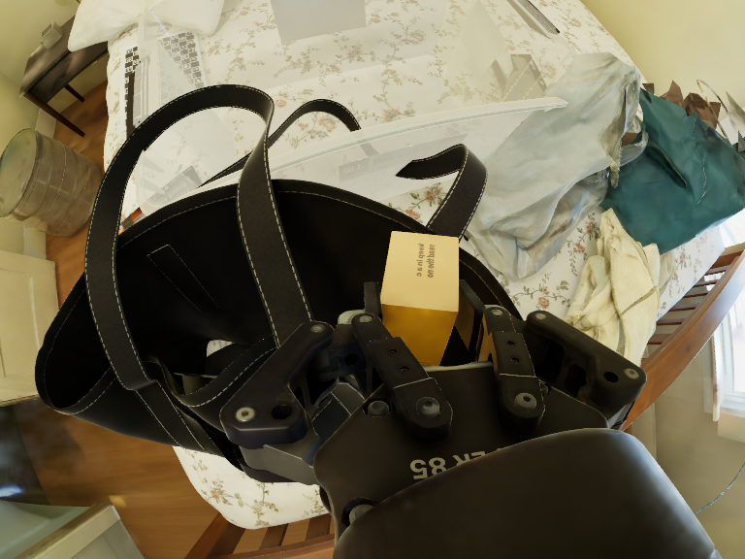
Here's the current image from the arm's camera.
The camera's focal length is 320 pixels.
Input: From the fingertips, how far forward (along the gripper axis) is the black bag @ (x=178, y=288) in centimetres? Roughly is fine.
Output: Roughly 11 cm
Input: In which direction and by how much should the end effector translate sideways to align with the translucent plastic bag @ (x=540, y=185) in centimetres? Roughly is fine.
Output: 20 cm right
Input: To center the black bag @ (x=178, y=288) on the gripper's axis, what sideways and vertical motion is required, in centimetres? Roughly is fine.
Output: 21 cm left, 4 cm down
